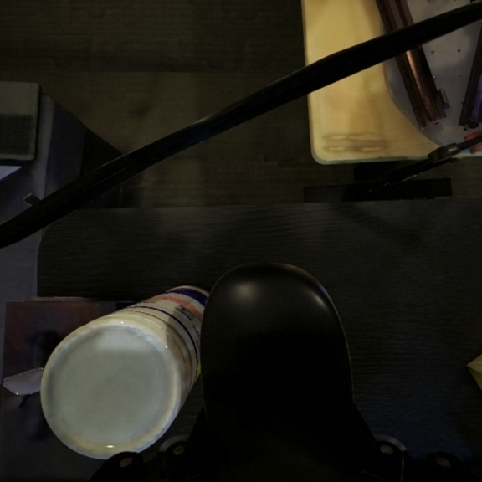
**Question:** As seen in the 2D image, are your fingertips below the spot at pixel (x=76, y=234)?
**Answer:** Yes.

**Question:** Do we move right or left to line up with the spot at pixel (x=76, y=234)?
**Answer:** From what I can see, left.

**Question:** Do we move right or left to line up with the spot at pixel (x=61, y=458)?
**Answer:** From what I can see, left.

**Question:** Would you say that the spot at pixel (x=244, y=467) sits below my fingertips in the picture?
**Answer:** Yes.

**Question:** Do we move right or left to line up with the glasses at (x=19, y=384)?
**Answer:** From what I can see, left.

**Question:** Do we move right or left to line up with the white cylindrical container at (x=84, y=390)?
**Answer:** From what I can see, left.

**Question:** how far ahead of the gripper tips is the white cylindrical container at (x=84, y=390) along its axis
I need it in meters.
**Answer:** Still 0.05 meters.

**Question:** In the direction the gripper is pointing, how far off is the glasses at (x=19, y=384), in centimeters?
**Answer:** 19 centimeters more.

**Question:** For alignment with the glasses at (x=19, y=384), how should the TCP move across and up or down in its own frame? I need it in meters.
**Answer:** To center the glasses at (x=19, y=384) on the tool axis, the gripper moves 0.32 meters to the left and 0.07 meters down.

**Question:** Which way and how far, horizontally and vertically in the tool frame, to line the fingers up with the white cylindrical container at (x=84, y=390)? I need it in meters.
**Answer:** Move the gripper 0.15 meters to the left and 0.01 meters down.

